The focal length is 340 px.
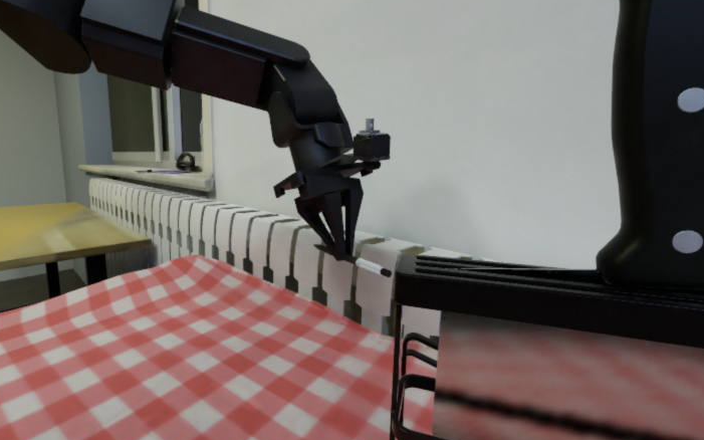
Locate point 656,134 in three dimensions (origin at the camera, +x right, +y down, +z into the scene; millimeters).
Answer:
(86, -25, 110)

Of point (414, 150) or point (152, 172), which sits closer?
point (414, 150)

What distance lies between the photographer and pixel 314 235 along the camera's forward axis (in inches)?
22.32

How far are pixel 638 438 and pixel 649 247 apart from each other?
66 mm

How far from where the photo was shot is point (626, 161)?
0.380 feet

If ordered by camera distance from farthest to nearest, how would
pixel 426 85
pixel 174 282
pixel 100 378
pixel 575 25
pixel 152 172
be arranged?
pixel 152 172
pixel 174 282
pixel 426 85
pixel 575 25
pixel 100 378

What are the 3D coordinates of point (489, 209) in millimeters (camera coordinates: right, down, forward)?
(174, -14, 476)

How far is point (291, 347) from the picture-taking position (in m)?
0.443

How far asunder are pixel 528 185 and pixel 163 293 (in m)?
0.591

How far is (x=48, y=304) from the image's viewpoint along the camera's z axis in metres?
0.496

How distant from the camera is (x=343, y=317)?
522 millimetres

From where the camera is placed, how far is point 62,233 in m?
1.021

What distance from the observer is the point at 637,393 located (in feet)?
0.416

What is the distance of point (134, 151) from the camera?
1.785 metres

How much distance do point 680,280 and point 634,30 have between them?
0.244 ft

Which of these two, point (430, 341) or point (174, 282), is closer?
point (430, 341)

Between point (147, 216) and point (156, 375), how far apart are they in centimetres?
86.2
